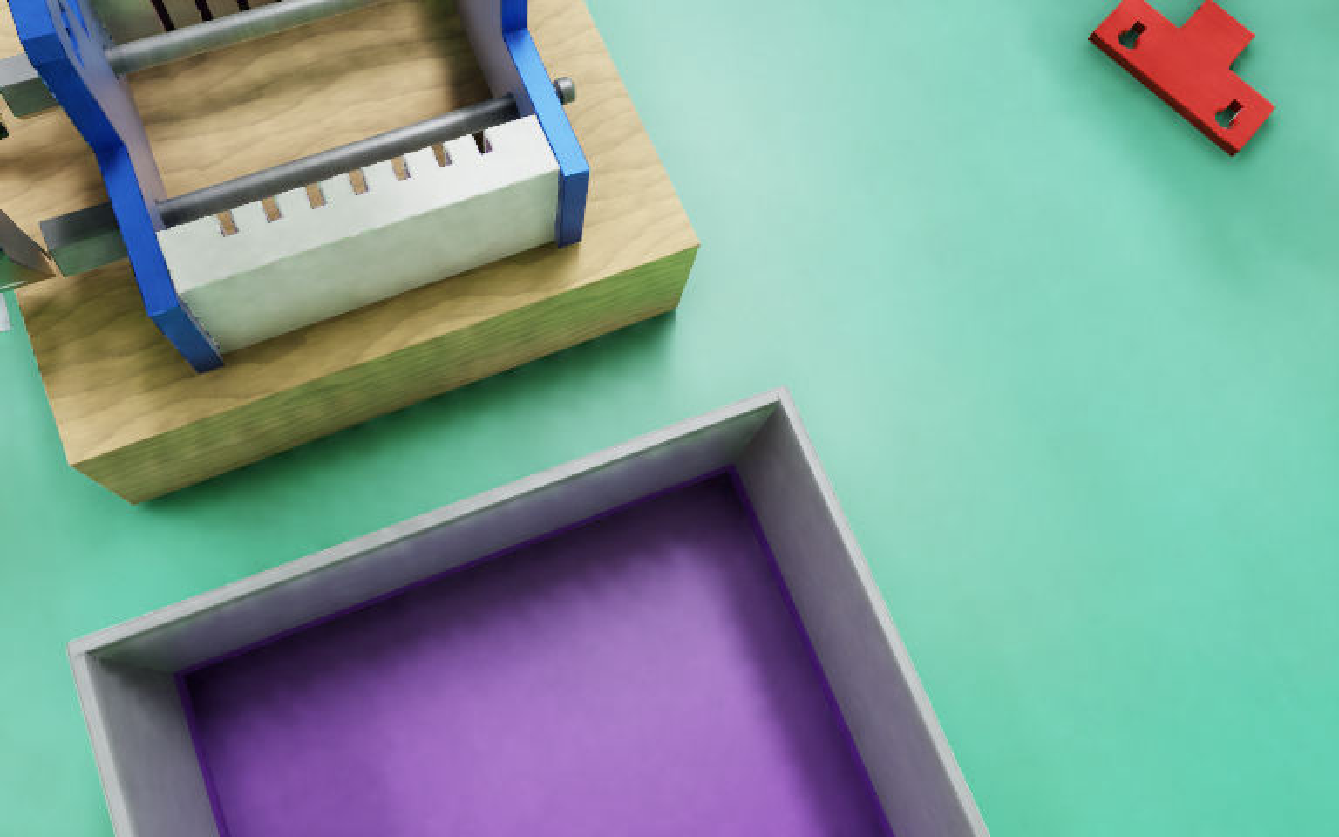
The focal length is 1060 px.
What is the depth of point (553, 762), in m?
0.256
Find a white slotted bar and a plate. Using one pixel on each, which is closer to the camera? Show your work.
White slotted bar: at (264, 267), depth ≈ 21.0 cm
Plate: at (497, 32), depth ≈ 23.5 cm
Compare the depths: 21.0 < 23.5
Closer to the camera: white slotted bar
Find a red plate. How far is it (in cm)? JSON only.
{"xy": [1202, 84], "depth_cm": 34.3}
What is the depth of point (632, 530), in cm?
27.5
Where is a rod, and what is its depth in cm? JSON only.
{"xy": [173, 40], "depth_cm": 23.7}
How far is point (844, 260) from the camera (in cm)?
31.2
